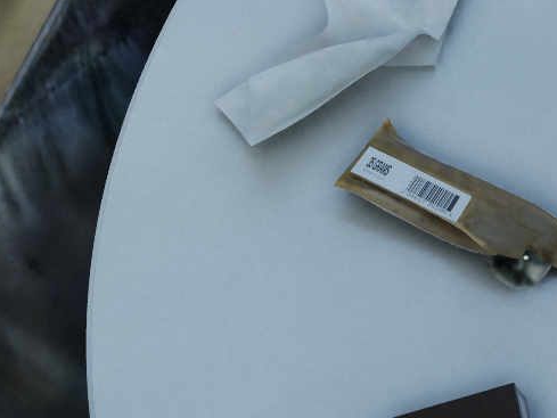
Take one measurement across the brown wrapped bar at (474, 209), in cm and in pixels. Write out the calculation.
Real size ~ 3.6 cm
Opposite edges: (455, 245), (490, 182)
Size in the image = sqrt((490 - 455)**2 + (245 - 182)**2) = 72 px
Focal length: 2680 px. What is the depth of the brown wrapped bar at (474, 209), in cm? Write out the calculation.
Depth = focal length * real size / size in the image = 2680 * 3.6 / 72 = 134.0 cm
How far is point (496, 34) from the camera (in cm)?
138.5
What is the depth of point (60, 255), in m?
1.93
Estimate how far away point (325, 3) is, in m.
1.43
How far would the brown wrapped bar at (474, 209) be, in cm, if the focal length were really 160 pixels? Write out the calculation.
Depth = focal length * real size / size in the image = 160 * 3.6 / 72 = 8.0 cm
